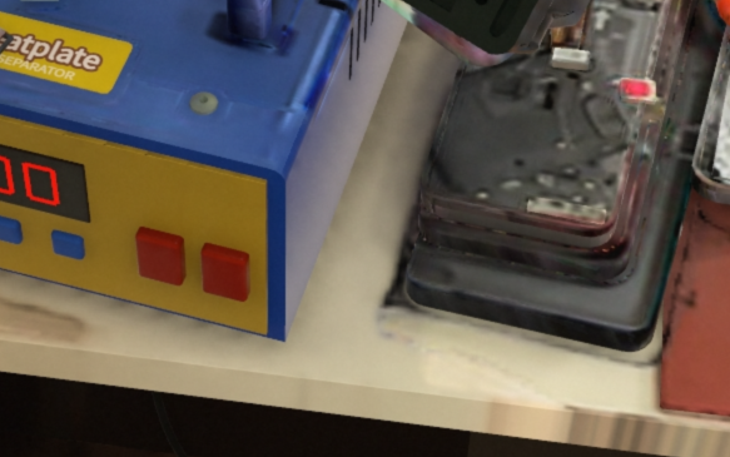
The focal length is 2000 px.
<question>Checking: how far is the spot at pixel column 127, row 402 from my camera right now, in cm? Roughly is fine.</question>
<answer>~149 cm</answer>
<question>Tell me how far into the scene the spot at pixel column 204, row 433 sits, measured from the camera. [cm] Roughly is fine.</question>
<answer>~151 cm</answer>
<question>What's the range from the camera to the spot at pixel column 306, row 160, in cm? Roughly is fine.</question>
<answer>~57 cm</answer>
